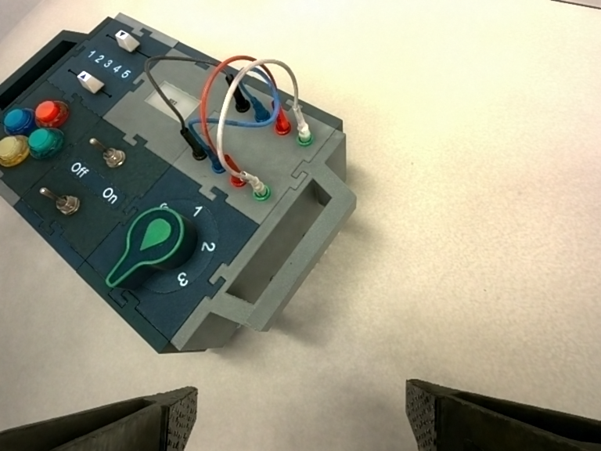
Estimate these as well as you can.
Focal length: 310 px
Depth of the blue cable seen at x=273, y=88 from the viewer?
20.2 centimeters.
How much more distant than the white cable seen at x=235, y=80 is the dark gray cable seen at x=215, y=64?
Something like 7.5 centimeters.
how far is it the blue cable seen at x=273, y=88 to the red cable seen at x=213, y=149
Around 5.7 centimeters.
